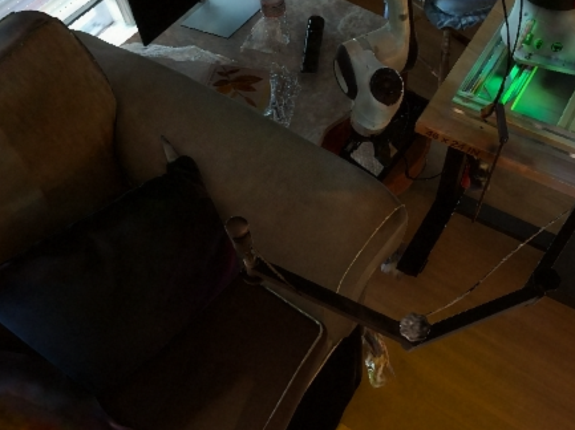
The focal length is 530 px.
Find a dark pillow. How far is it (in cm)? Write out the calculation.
Position in the image: (112, 295)
Edges: (26, 342), (213, 204)
Size in the image = sqrt((213 - 26)^2 + (342 - 204)^2) = 232 px
Physical size ≈ 42.3 cm
Distance = focal length * physical size / size in the image = 530 * 42.3 / 232 = 96.6 cm
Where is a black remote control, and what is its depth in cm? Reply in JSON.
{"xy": [311, 37], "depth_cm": 140.3}
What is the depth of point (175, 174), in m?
1.021
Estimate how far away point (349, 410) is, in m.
1.545
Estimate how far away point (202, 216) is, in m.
1.018
